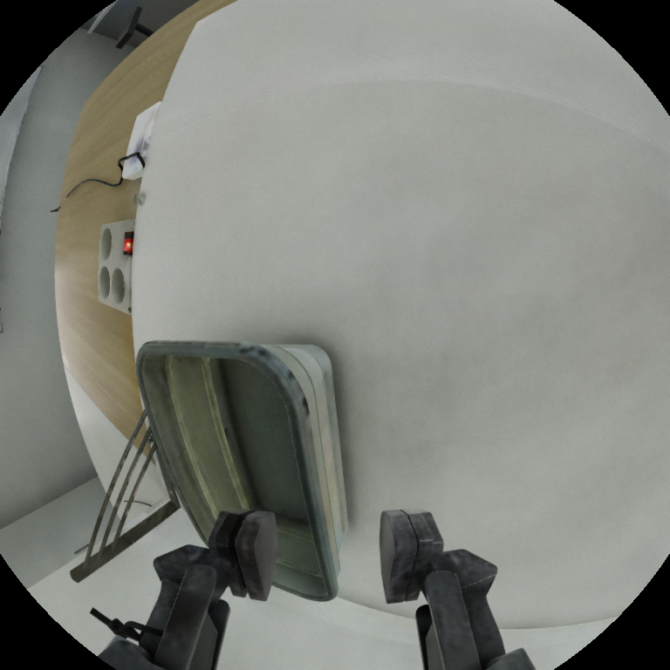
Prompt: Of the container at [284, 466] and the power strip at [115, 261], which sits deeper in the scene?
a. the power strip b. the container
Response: a

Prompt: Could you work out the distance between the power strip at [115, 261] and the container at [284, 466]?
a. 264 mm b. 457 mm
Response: a

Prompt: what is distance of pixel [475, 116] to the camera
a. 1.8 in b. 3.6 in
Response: b

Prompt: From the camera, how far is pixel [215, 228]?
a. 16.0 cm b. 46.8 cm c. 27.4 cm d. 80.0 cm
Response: a

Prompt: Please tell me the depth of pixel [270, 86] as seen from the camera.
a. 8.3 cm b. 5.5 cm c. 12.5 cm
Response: c

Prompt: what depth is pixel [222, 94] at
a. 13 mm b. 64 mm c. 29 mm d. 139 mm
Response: d

